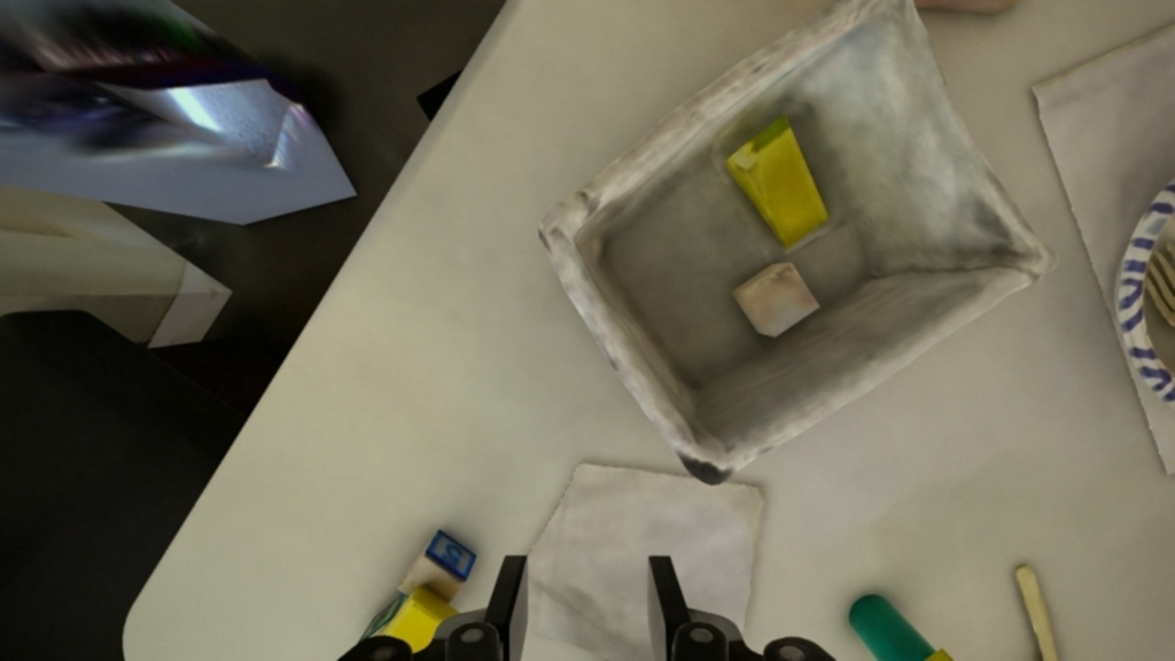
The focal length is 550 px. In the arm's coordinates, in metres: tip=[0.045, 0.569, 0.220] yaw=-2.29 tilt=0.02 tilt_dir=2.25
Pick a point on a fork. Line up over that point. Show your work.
Fork: at (1164, 287)
Spot straight below the gripper: (588, 443)
Offset right in the picture: about 0.327 m
Offset up in the picture: about 0.091 m
Picture right, in the arm's axes = (cos(yaw), sin(yaw)) = (cos(-2.29), sin(-2.29)) = (-0.659, -0.752)
Picture up, in the arm's axes = (-sin(yaw), cos(yaw)) = (0.752, -0.659)
Move = offset right * picture right + offset up * picture up = 0.327 * (-0.659, -0.752) + 0.091 * (0.752, -0.659) = (-0.147, -0.306) m
Goal = tip + move = (0.045, 0.569) + (-0.147, -0.306) = (-0.102, 0.263) m
Distance to move = sqrt((-0.147)^2 + (-0.306)^2) = 0.339 m
Lined up to begin with (within 0.02 m)? 0.339 >= 0.02, so no
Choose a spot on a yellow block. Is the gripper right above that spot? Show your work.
Yellow block: at (777, 195)
Spot straight below the gripper: (588, 443)
Offset right in the picture: about 0.101 m
Offset up in the picture: about 0.141 m
Picture right, in the arm's axes = (cos(yaw), sin(yaw)) = (cos(-2.29), sin(-2.29)) = (-0.659, -0.752)
Picture up, in the arm's axes = (-sin(yaw), cos(yaw)) = (0.752, -0.659)
Move = offset right * picture right + offset up * picture up = 0.101 * (-0.659, -0.752) + 0.141 * (0.752, -0.659) = (0.039, -0.169) m
Goal = tip + move = (0.045, 0.569) + (0.039, -0.169) = (0.084, 0.400) m
Distance to move = sqrt(0.039^2 + (-0.169)^2) = 0.173 m
Lined up (within 0.02 m)? 0.173 >= 0.02, so no
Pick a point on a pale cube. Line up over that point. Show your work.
Pale cube: at (786, 297)
Spot straight below the gripper: (588, 443)
Offset right in the picture: about 0.104 m
Offset up in the picture: about 0.087 m
Picture right, in the arm's axes = (cos(yaw), sin(yaw)) = (cos(-2.29), sin(-2.29)) = (-0.659, -0.752)
Picture up, in the arm's axes = (-sin(yaw), cos(yaw)) = (0.752, -0.659)
Move = offset right * picture right + offset up * picture up = 0.104 * (-0.659, -0.752) + 0.087 * (0.752, -0.659) = (-0.003, -0.136) m
Goal = tip + move = (0.045, 0.569) + (-0.003, -0.136) = (0.042, 0.433) m
Distance to move = sqrt((-0.003)^2 + (-0.136)^2) = 0.136 m
Lined up to begin with (within 0.02 m)? 0.136 >= 0.02, so no
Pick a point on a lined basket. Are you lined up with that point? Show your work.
Lined basket: at (913, 285)
Spot straight below the gripper: (588, 443)
Offset right in the picture: about 0.161 m
Offset up in the picture: about 0.093 m
Picture right, in the arm's axes = (cos(yaw), sin(yaw)) = (cos(-2.29), sin(-2.29)) = (-0.659, -0.752)
Picture up, in the arm's axes = (-sin(yaw), cos(yaw)) = (0.752, -0.659)
Move = offset right * picture right + offset up * picture up = 0.161 * (-0.659, -0.752) + 0.093 * (0.752, -0.659) = (-0.036, -0.182) m
Goal = tip + move = (0.045, 0.569) + (-0.036, -0.182) = (0.009, 0.387) m
Distance to move = sqrt((-0.036)^2 + (-0.182)^2) = 0.186 m
Lined up (within 0.02 m)? 0.186 >= 0.02, so no
